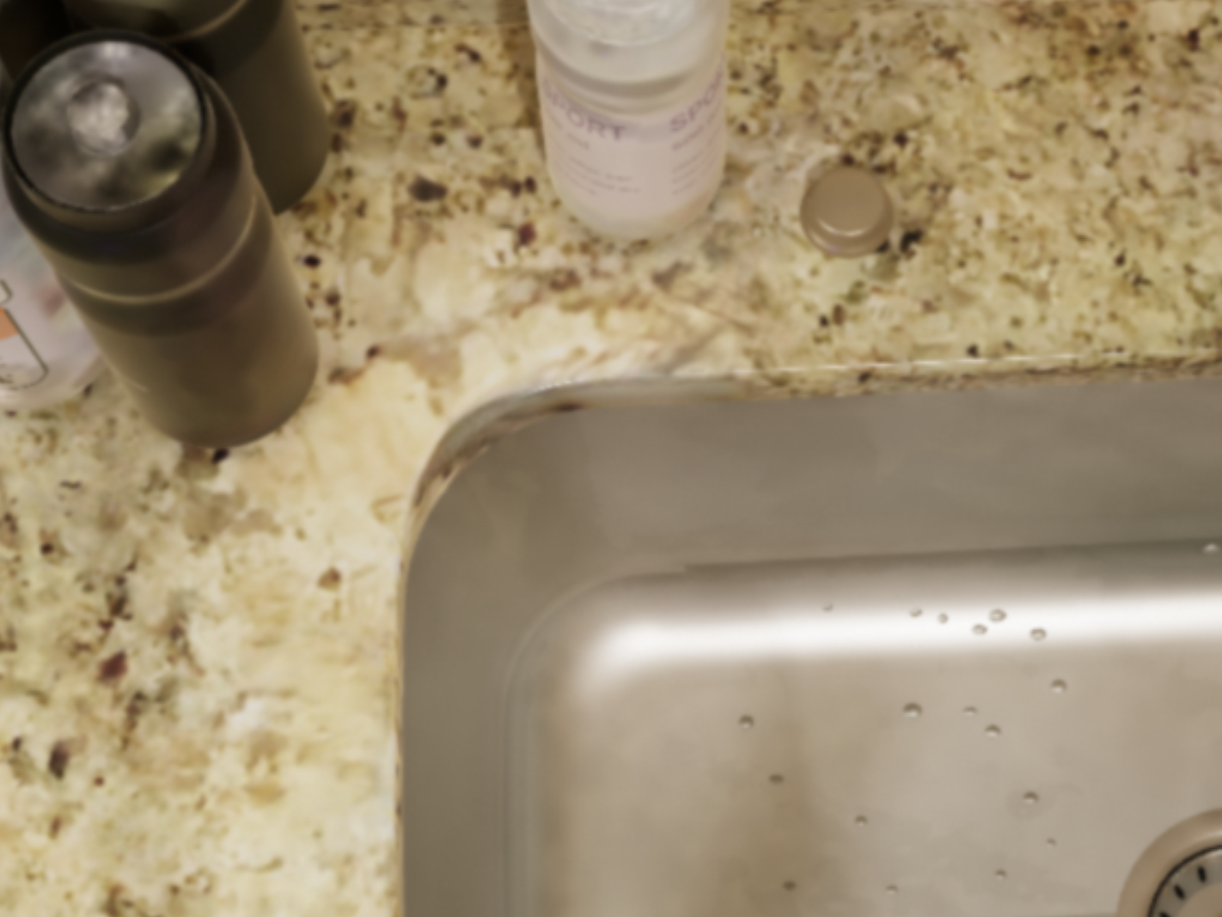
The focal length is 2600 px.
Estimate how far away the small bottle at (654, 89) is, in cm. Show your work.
Real span ≈ 6.6 cm
Edge pixels: (538, 91), (727, 88)
Span in the image = √((727 - 538)² + (91 - 88)²) = 189 px
Distance = focal length · real span / span in the image = 2600 · 6.6 / 189 = 90.8 cm
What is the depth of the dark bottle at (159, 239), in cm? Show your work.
Real span ≈ 7.2 cm
Edge pixels: (61, 288), (263, 188)
Span in the image = √((263 - 61)² + (288 - 188)²) = 225 px
Distance = focal length · real span / span in the image = 2600 · 7.2 / 225 = 83.2 cm
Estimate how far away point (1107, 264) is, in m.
0.995
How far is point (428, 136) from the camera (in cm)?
99.8
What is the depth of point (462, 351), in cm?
97.4
